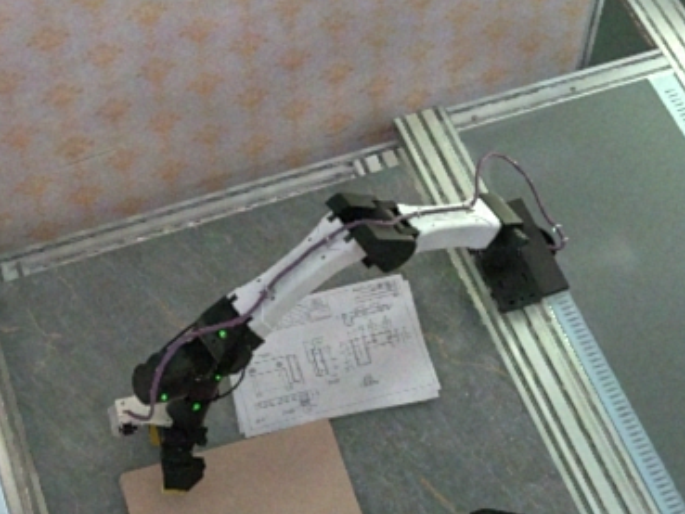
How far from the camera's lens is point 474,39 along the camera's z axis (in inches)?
93.01

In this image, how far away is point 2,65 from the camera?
6.630 ft

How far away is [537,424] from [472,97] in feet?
2.026

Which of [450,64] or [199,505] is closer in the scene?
[199,505]

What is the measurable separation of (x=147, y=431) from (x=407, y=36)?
73.1 centimetres

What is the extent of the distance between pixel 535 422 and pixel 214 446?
18.71 inches

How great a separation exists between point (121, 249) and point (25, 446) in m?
0.347

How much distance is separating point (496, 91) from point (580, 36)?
17.2cm

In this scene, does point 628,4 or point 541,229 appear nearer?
point 541,229

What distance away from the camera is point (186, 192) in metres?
2.411

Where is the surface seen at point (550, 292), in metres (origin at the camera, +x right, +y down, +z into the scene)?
(0.323, 0.055, 2.257)

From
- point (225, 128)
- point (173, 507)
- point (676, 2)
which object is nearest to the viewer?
point (173, 507)

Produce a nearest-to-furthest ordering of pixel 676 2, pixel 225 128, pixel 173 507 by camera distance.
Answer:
pixel 173 507, pixel 225 128, pixel 676 2

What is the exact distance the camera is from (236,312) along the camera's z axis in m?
1.925

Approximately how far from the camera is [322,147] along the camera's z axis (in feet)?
8.034

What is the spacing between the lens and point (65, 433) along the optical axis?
6.976 feet

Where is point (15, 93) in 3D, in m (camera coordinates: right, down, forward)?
(-0.462, -0.231, 2.076)

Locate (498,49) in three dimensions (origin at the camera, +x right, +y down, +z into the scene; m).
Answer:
(0.259, -0.346, 2.407)

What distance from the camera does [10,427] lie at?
2162 mm

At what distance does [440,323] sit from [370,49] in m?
0.446

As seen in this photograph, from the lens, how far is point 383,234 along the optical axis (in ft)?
6.308

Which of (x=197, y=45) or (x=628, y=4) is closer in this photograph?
(x=197, y=45)

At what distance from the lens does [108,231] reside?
239.0cm
